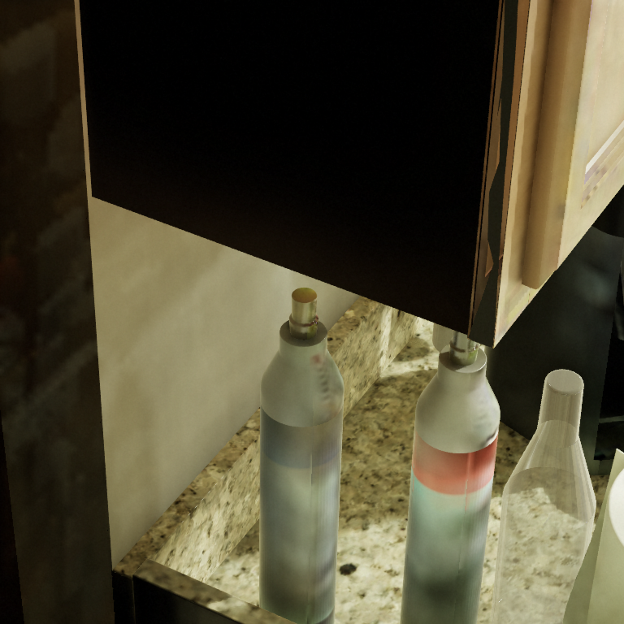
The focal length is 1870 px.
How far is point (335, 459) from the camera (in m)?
1.466
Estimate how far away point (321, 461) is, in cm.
145.2
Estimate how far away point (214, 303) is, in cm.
152.9
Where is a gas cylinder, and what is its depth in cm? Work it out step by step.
Location: (301, 411)
Opposite edges: (260, 455), (341, 456)
Apparent size = √((341 - 260)² + (456 - 455)²) = 81 px
Real size ≈ 6.3 cm
Depth = focal length × real size / apparent size = 1870 × 6.3 / 81 = 145.4 cm
